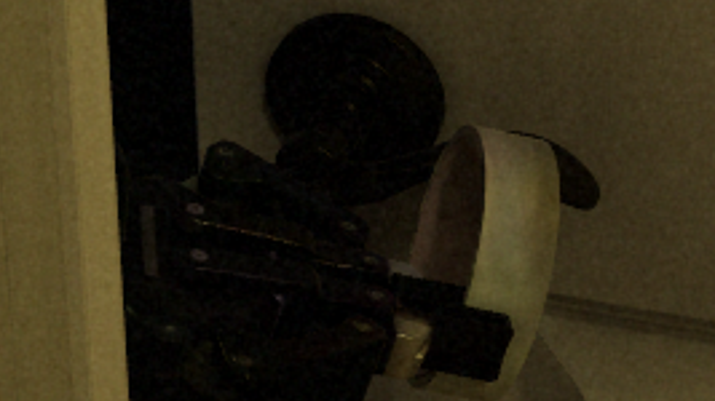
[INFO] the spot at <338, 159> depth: 133 cm
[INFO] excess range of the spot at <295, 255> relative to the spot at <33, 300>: 34 cm
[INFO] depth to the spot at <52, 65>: 83 cm
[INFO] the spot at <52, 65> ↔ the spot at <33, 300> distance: 5 cm
